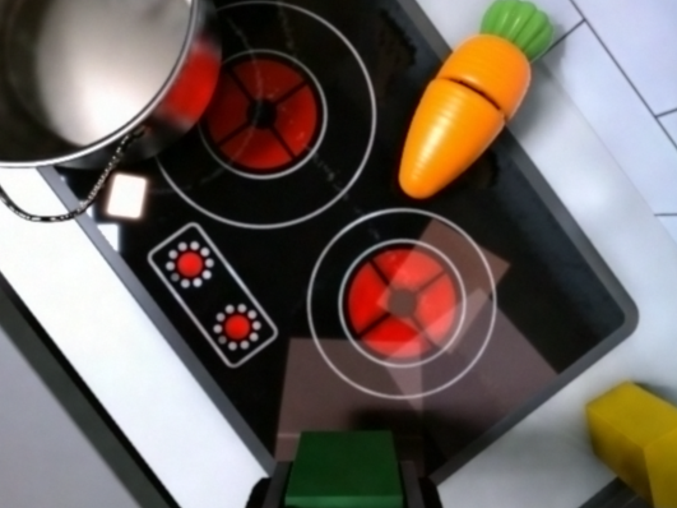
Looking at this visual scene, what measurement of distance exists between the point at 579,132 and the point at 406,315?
126 mm

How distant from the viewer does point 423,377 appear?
19.3 centimetres

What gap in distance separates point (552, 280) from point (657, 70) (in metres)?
0.097

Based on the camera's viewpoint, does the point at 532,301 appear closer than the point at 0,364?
Yes

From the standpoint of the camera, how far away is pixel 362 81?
0.183 metres

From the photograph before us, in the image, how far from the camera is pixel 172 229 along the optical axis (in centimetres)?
18.9

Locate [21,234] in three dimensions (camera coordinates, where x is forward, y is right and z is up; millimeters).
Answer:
(195, -148, 10)

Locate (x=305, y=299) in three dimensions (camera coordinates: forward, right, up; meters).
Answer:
(0.191, -0.015, -0.020)

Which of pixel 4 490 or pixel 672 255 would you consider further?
pixel 4 490

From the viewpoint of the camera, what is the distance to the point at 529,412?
19.5 cm

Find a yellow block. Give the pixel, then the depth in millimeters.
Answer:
[668,448], 158 millimeters

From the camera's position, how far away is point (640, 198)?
0.190 meters

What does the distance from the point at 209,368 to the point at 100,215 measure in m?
0.087

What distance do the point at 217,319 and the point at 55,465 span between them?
0.240m

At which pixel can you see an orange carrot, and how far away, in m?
(459, 115), 0.150 m

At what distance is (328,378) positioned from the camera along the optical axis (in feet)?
0.636

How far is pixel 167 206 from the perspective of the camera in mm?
189

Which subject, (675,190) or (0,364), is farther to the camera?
(0,364)

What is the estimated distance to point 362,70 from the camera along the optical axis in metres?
0.183
